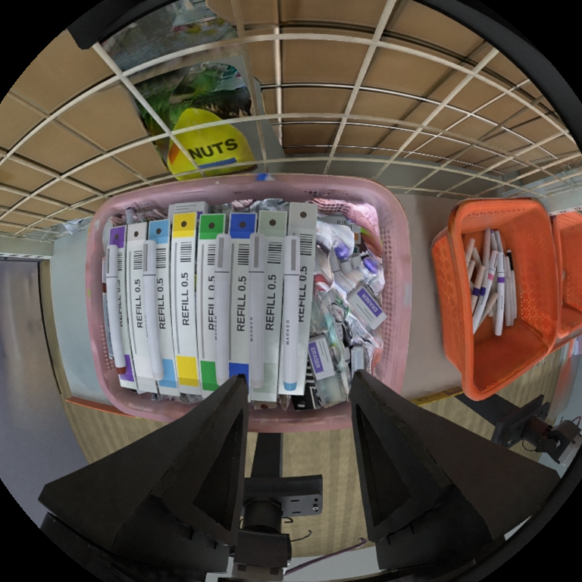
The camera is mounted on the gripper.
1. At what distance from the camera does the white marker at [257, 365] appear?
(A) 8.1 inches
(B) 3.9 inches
A
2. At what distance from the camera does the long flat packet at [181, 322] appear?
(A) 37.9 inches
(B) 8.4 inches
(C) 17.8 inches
B
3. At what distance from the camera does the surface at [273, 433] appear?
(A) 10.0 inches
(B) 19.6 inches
B
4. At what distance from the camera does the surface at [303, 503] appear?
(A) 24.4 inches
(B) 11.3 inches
B
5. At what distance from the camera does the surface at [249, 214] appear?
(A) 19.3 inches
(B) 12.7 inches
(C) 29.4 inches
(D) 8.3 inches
D
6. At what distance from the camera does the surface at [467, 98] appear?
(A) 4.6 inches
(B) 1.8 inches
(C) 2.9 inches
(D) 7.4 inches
A
